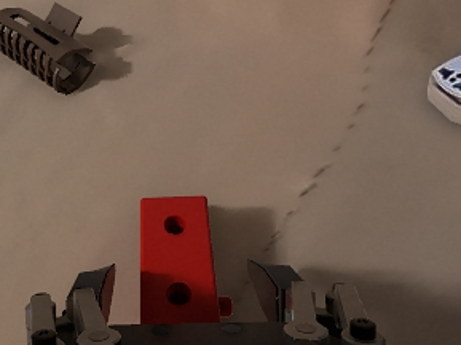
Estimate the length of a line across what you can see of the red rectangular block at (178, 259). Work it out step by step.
True span ≈ 3.4 cm
Endpoints: (140, 259), (213, 259)
Apparent span = 213 − 140 = 73 px
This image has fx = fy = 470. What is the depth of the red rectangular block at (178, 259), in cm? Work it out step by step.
Depth = focal length × true span / apparent span = 470 × 3.4 / 73 = 21.9 cm
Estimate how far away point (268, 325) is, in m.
0.136
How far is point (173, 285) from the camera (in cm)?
21.4
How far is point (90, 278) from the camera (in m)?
0.185
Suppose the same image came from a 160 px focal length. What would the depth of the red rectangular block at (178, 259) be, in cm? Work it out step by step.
Depth = focal length × true span / apparent span = 160 × 3.4 / 73 = 7.5 cm
